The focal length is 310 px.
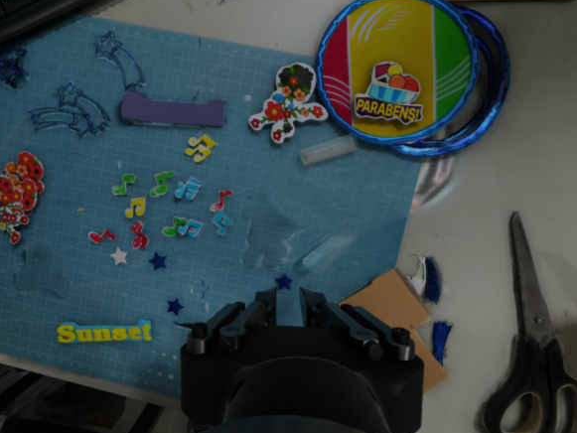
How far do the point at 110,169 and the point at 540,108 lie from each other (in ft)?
1.105

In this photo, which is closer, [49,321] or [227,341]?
[227,341]

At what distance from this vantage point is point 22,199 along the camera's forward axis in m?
0.232

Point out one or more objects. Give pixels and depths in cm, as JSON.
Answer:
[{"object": "blue foil rings", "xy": [425, 153], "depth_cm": 24.4}, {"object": "black handled scissors", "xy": [530, 366], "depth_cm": 25.4}, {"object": "colourful ice cream bowl cutout", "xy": [377, 106], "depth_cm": 23.3}]

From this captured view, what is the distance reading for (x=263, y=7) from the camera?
0.782 ft

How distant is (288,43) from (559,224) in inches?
9.85

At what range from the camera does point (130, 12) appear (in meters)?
0.233

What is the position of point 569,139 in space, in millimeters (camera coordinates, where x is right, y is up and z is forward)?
(207, 57, 256)

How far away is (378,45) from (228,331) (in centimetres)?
22.7

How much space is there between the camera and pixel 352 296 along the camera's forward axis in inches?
9.83

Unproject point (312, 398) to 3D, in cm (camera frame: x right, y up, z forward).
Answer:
(0.5, -4.4, 7.4)

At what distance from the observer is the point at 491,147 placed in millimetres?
253

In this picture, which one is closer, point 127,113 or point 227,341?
point 227,341

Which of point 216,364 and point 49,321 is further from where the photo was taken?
point 49,321

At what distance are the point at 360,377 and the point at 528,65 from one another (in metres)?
0.271

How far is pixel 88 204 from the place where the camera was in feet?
0.787

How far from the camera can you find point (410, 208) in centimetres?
25.4

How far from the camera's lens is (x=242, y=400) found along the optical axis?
8.2cm
